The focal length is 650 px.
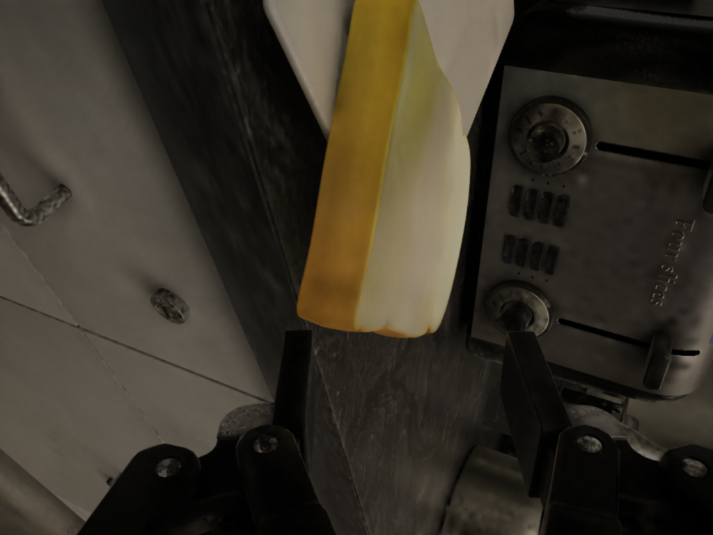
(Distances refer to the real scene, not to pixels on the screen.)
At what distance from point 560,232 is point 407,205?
251 mm

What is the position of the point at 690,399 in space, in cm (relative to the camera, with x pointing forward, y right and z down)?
(115.5, 59.3, 23.4)

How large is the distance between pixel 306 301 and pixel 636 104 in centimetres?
27.9

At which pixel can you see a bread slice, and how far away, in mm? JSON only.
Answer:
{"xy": [378, 277], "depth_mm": 210}

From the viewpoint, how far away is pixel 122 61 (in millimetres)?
218

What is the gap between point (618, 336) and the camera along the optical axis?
470 mm

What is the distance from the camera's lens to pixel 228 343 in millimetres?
351

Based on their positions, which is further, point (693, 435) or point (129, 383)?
point (693, 435)

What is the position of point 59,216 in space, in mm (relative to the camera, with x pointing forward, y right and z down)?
(329, -150, -26)

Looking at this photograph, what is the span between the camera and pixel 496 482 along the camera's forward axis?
729 millimetres

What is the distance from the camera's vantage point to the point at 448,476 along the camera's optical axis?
692 millimetres

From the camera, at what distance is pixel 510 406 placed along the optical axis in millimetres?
167

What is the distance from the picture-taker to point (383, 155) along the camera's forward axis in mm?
199

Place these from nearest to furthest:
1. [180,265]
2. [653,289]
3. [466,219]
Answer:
[180,265], [653,289], [466,219]

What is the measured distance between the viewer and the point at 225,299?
1.028 feet

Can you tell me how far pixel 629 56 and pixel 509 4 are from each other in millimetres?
76

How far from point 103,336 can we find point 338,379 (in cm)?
19.8

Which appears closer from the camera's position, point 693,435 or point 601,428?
point 601,428
